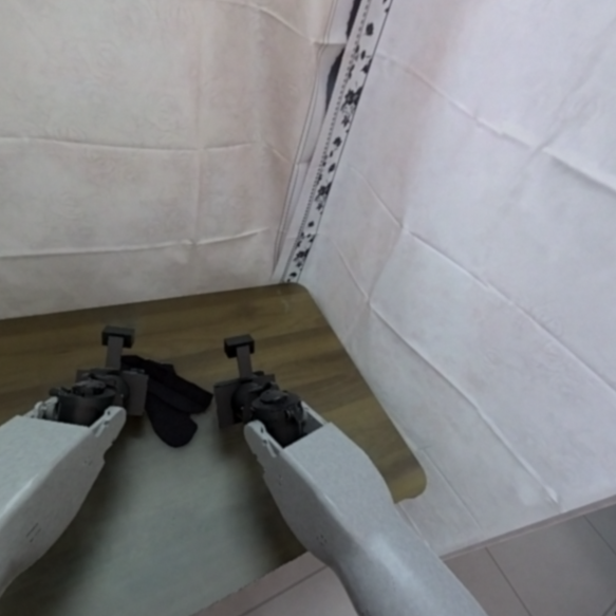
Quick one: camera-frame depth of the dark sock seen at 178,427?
About 24.2 in.
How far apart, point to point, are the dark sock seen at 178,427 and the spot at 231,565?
About 9.4 in.
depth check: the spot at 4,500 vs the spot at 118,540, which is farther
The spot at 118,540.
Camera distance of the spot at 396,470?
About 26.9 in.
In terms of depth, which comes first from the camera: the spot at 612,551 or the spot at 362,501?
The spot at 362,501.
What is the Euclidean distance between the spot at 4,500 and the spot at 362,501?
About 12.9 in.
